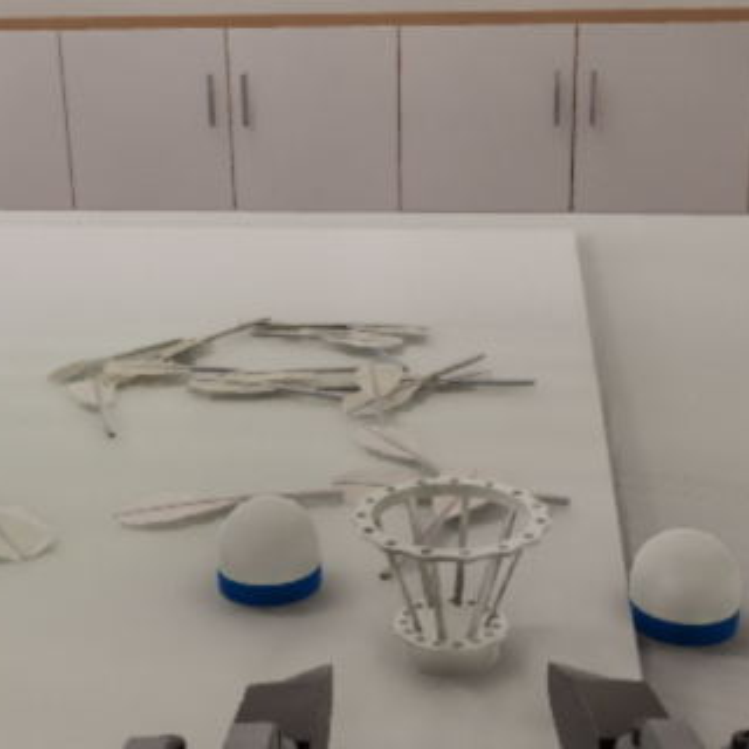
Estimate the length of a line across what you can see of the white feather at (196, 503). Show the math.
True span ≈ 6.8 cm
Edge pixels: (114, 512), (343, 489)
Span in pixels = √((343 - 114)² + (512 - 489)²) = 230 px
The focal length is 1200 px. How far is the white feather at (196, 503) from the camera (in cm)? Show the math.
Depth = focal length · true span / span in pixels = 1200 · 6.8 / 230 = 35.5 cm
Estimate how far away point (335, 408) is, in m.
0.443
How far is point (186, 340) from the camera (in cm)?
52.5
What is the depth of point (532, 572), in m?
0.312
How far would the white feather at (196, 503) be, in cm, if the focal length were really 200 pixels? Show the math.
Depth = focal length · true span / span in pixels = 200 · 6.8 / 230 = 5.9 cm
